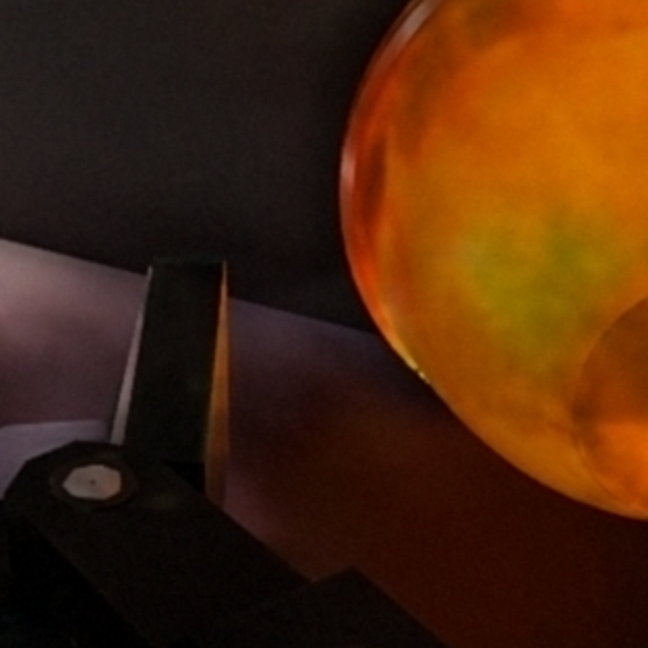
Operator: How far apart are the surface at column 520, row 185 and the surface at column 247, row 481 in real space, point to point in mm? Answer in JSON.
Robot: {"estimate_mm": 48}
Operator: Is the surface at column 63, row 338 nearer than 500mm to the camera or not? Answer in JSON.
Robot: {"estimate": true}
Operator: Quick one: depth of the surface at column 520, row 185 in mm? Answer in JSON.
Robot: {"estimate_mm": 182}
